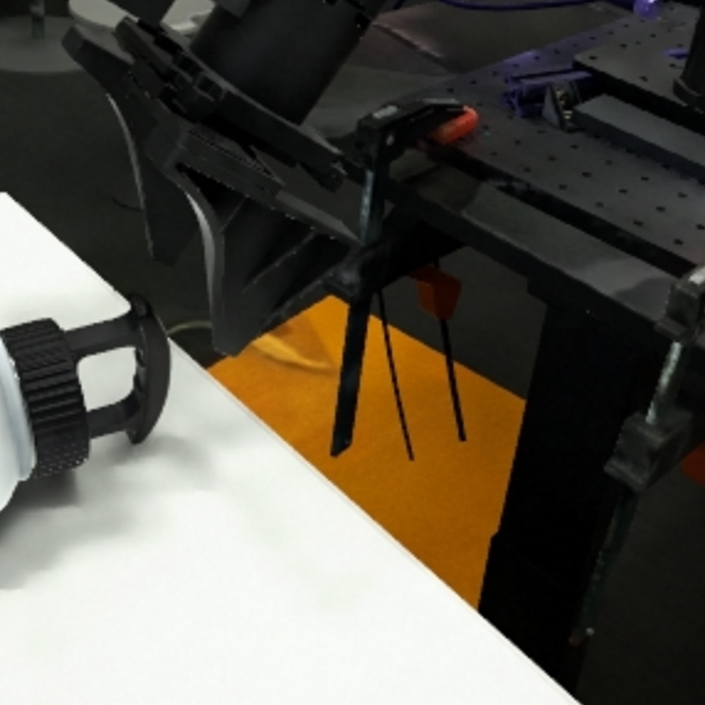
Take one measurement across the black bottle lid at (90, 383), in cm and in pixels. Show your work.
True size ≈ 7.0 cm
Endpoints: (27, 401), (172, 361)
Size in the image = sqrt((172 - 27)^2 + (401 - 361)^2) = 150 px
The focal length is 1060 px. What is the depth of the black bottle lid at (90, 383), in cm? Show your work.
Distance = focal length * true size / size in the image = 1060 * 7.0 / 150 = 49.5 cm
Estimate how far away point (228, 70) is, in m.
0.418
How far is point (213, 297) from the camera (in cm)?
43.9
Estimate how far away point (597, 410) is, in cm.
68.5
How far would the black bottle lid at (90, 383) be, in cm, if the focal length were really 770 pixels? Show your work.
Distance = focal length * true size / size in the image = 770 * 7.0 / 150 = 35.9 cm
